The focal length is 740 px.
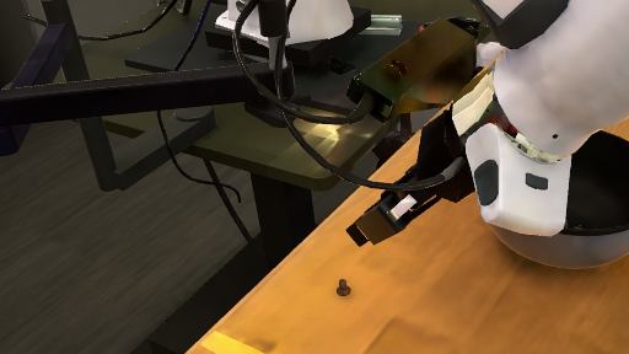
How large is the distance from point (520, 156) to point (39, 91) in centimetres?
37.3

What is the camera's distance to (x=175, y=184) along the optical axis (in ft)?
7.666

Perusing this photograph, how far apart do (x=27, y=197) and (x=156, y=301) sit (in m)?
0.750

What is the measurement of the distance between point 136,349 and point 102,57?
681 millimetres

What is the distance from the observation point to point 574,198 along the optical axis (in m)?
0.820

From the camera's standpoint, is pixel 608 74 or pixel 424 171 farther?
pixel 424 171

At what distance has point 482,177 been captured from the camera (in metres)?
0.527

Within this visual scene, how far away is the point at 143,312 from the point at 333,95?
3.403 feet

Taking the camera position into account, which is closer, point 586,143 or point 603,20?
point 603,20

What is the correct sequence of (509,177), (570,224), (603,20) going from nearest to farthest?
1. (603,20)
2. (509,177)
3. (570,224)

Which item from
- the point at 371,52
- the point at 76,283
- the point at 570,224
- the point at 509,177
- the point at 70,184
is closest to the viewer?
the point at 509,177

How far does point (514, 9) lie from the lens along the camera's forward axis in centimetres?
48.4

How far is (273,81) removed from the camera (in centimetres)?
58.1

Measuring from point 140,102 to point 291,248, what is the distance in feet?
2.850

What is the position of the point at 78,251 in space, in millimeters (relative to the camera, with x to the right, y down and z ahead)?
(-671, 211, 2098)

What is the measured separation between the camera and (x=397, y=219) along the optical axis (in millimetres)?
601

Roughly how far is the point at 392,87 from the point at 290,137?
1.506 ft

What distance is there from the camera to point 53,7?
2.578 feet

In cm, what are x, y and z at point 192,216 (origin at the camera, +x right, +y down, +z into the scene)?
(-36.1, 11.8, 218.1)

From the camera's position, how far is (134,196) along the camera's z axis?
230.7cm

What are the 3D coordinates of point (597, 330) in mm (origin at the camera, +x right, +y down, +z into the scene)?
(259, 140, 675)

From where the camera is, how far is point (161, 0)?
1.479 metres

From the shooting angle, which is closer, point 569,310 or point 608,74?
point 608,74
